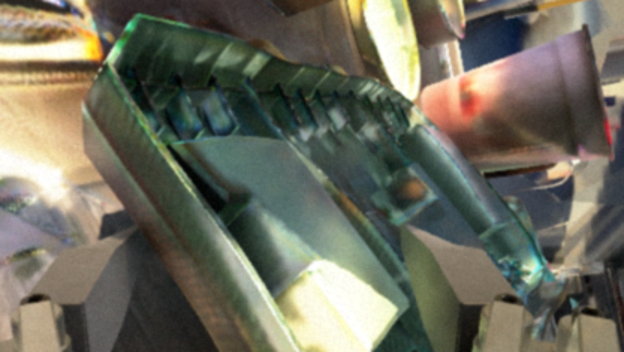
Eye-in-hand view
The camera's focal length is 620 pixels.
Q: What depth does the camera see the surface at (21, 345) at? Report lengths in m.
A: 0.090 metres
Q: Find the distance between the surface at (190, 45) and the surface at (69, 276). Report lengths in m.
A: 0.096 metres
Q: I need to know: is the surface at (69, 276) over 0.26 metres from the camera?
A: Nope
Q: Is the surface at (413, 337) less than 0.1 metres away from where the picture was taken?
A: Nope
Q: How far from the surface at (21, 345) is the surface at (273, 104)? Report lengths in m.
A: 0.187 metres
